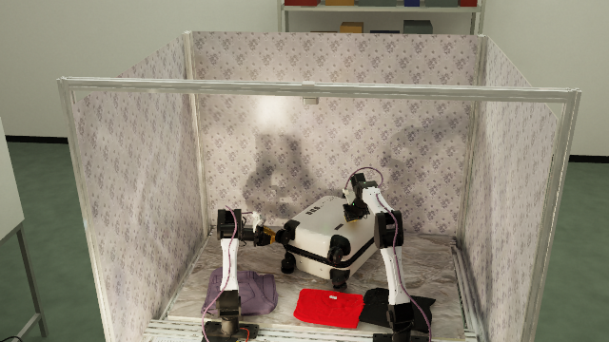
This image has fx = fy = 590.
[request] Which is farther out, the spot at pixel 527,148 or the red folded shirt at pixel 338,309?
[reply] The red folded shirt at pixel 338,309.
[request] Compute the norm of the vector from the spot at pixel 138,108 to the red folded shirt at pixel 338,309.
[reply] Approx. 103 cm.
[request] If I drew a straight line from the spot at pixel 149,316 to the spot at pixel 175,65, how long would it be?
[reply] Approx. 99 cm.
[request] Is the distance from the camera to the spot at pixel 437,64 greater than the distance to the spot at pixel 143,124?
[reply] Yes.
[request] Would you say the spot at pixel 255,202 or the spot at pixel 149,316 is farther from the camera?
[reply] The spot at pixel 255,202.
